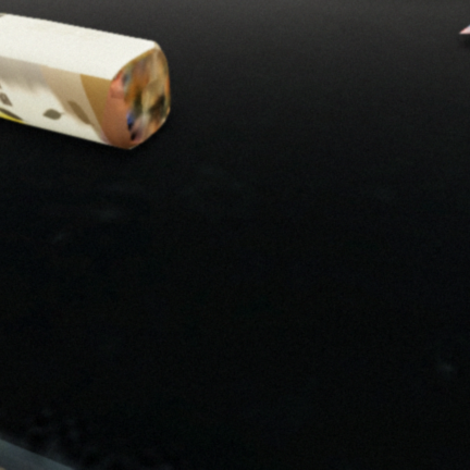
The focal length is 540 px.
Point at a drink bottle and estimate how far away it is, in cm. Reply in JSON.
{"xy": [60, 76], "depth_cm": 32.4}
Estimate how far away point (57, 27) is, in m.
0.351
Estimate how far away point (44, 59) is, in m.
0.327
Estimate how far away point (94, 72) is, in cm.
31.5
